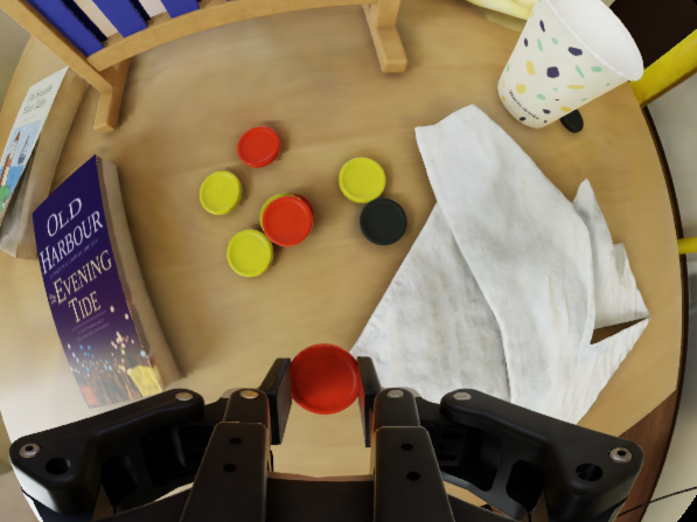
Is the white cloth at [497, 262] left or right of the robot hand?
Answer:
Right
Robot, how far are your fingertips from the yellow disc at [222, 201]? Round it.
Answer:
5 inches
distance gripper fingertips→the purple book at [103, 264]? Round it.
Answer:
7 inches
